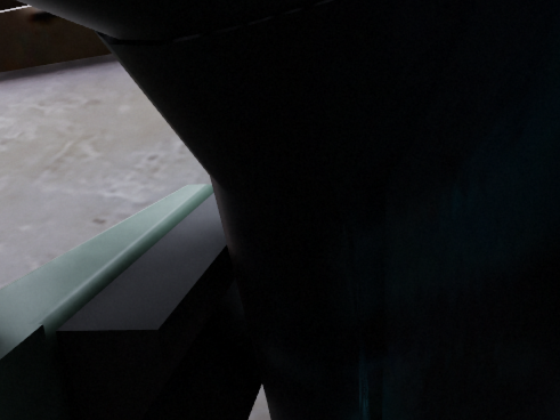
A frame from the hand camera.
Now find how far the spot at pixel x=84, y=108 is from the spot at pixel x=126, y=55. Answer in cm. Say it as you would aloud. Forty-eight centimetres.
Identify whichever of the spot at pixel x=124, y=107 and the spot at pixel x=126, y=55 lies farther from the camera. The spot at pixel x=124, y=107.
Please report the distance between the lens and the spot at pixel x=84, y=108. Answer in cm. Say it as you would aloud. Fifty-one centimetres.
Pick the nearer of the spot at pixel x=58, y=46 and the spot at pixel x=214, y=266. The spot at pixel x=214, y=266.
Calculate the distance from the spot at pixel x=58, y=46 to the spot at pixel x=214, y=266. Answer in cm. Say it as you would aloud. Fifty-nine centimetres.
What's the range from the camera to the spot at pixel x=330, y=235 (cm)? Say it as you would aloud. Six centimetres.
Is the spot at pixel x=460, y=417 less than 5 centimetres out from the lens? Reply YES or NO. NO.
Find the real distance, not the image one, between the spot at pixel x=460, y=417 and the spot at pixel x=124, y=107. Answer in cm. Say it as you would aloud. Forty-four centimetres.
